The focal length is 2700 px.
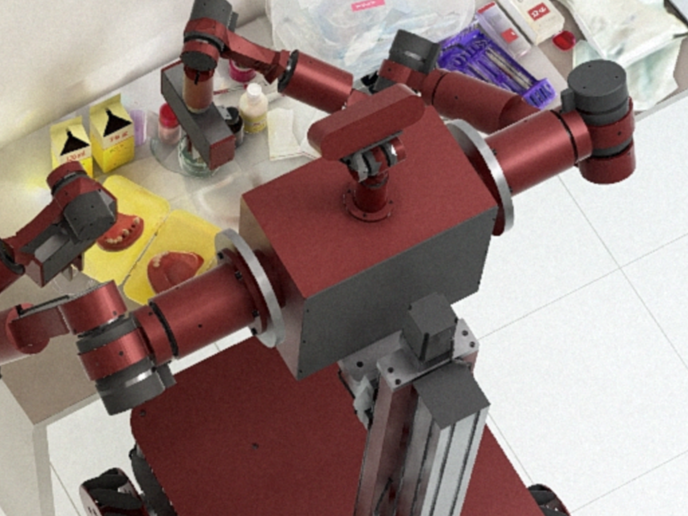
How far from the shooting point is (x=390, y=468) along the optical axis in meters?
4.012

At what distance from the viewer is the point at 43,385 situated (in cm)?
414.0

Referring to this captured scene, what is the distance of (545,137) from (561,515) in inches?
42.47

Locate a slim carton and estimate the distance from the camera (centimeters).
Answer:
[496, 23], 445.0 centimeters

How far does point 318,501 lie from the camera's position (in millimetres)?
4504

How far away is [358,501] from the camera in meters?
4.178

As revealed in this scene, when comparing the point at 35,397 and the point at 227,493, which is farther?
the point at 227,493

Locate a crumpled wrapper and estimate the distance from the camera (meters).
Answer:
(604, 11), 4.453 meters

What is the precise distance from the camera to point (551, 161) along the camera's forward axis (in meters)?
3.803

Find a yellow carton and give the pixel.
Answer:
[110,146]

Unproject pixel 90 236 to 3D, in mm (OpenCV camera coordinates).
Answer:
(-361, -31, 3839)

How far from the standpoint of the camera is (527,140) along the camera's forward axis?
379.3 centimetres

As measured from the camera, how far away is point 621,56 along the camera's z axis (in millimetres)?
4423

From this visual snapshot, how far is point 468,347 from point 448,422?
0.114 m

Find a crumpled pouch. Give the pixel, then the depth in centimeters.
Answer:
(653,83), 443.2 centimeters

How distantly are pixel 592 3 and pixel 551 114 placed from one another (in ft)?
2.252

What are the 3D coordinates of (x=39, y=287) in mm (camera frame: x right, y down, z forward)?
(-476, 46, 4213)

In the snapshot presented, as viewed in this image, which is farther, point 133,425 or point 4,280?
point 133,425

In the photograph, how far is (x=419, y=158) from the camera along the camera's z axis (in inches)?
146.06

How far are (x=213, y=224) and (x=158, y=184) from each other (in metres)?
0.113

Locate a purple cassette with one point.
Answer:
(445, 60)

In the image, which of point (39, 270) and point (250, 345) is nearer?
point (39, 270)
